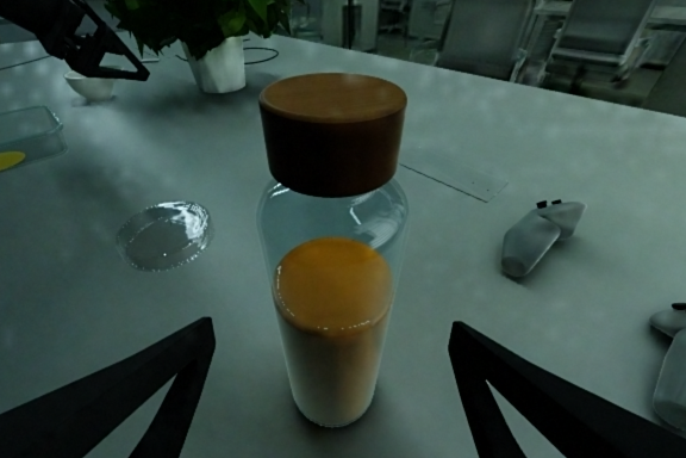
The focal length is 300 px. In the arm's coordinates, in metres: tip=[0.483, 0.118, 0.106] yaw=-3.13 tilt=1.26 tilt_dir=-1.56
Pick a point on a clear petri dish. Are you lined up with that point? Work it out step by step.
Clear petri dish: pixel (174, 241)
Spot straight below the gripper: (332, 444)
Offset right in the picture: about -0.179 m
Offset up in the picture: about 0.179 m
Picture right, in the arm's axes = (cos(yaw), sin(yaw)) = (cos(-3.13), sin(-3.13)) = (-1.000, -0.012)
Picture up, in the arm's axes = (-sin(yaw), cos(yaw)) = (0.012, -1.000)
Move = offset right * picture right + offset up * picture up = -0.179 * (-1.000, -0.012) + 0.179 * (0.012, -1.000) = (0.181, -0.177) m
New position = tip + move = (0.483, 0.118) + (0.181, -0.177) = (0.664, -0.059) m
Distance to move = sqrt(0.181^2 + (-0.177)^2) = 0.253 m
Lined up (within 0.02 m)? 0.253 >= 0.02, so no
